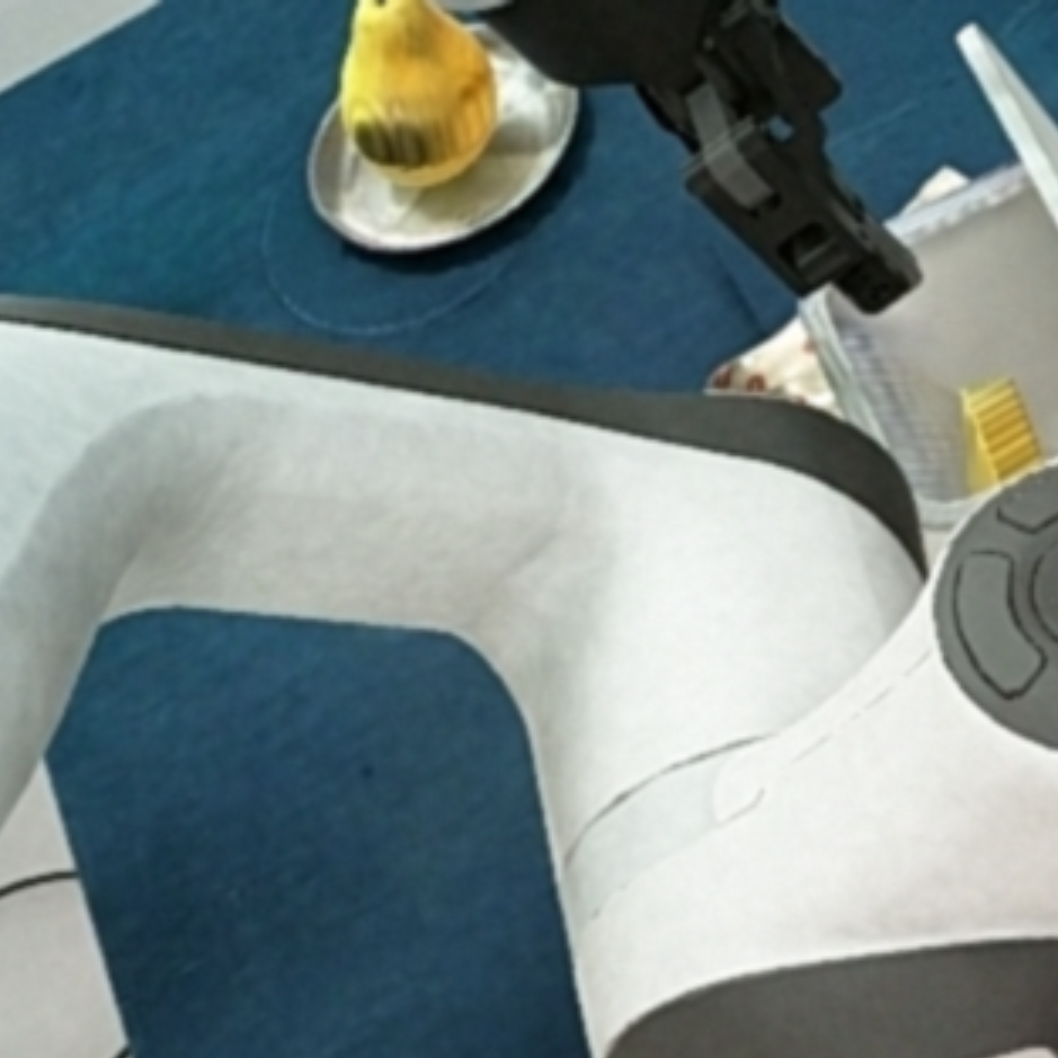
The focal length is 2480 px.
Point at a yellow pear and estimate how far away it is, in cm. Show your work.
Pixel: (400, 116)
Endpoints: (341, 92), (496, 92)
Span in pixels = 496 - 341 = 155 px
Actual span ≈ 7.2 cm
Distance from the camera = focal length * actual span / span in pixels = 2480 * 7.2 / 155 = 115.2 cm
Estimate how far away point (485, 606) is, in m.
0.545
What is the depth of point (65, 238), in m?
1.274
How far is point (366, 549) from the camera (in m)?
0.510
